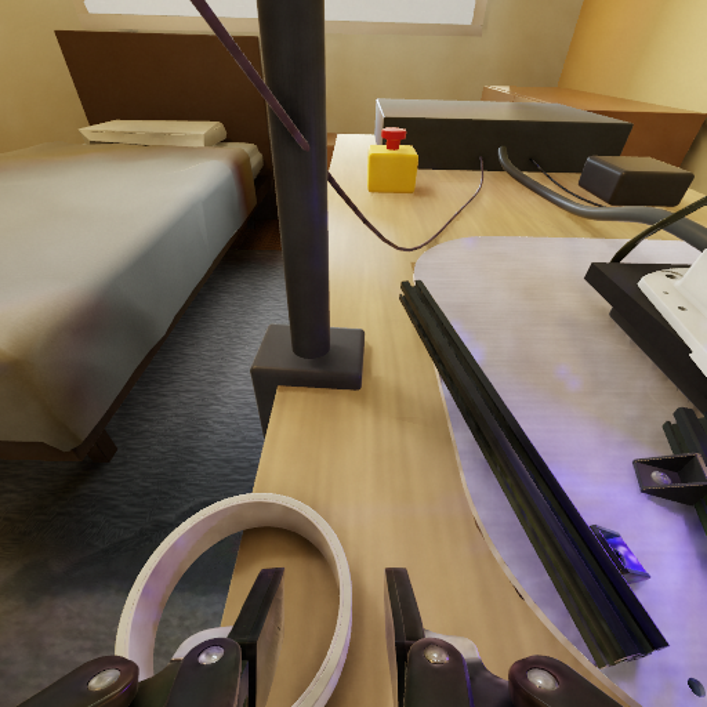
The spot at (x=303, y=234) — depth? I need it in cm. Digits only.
20.5
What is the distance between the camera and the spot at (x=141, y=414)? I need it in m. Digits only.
1.203
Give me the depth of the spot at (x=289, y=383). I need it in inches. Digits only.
10.2
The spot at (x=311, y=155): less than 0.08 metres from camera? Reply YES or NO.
NO
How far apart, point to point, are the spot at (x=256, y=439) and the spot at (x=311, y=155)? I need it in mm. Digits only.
1063
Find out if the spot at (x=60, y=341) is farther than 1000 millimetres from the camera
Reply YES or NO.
NO
